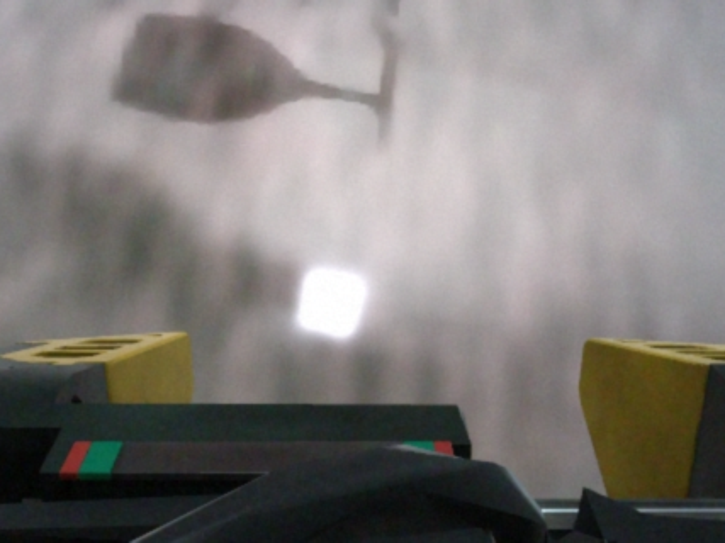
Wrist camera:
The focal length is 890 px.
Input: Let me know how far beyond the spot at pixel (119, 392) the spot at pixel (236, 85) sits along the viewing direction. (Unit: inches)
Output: With the spot at pixel (119, 392) set to zero depth, the spot at pixel (236, 85) sits at 19.4 inches.
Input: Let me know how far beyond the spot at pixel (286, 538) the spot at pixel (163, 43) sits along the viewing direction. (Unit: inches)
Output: With the spot at pixel (286, 538) set to zero depth, the spot at pixel (163, 43) sits at 23.7 inches.
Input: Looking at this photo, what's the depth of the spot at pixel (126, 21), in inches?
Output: Seen from the camera, the spot at pixel (126, 21) lies at a depth of 25.3 inches.
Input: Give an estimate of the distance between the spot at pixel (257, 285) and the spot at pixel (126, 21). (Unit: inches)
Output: The spot at pixel (257, 285) and the spot at pixel (126, 21) sit about 9.1 inches from each other.
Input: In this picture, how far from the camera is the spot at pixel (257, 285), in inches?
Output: From the viewpoint of this photo, the spot at pixel (257, 285) is 22.5 inches away.
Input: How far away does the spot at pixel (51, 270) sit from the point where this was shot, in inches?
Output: The distance from the camera to the spot at pixel (51, 270) is 22.2 inches.
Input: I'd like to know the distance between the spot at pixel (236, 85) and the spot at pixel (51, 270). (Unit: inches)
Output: A string stretched from the spot at pixel (236, 85) to the spot at pixel (51, 270) would measure 7.2 inches.
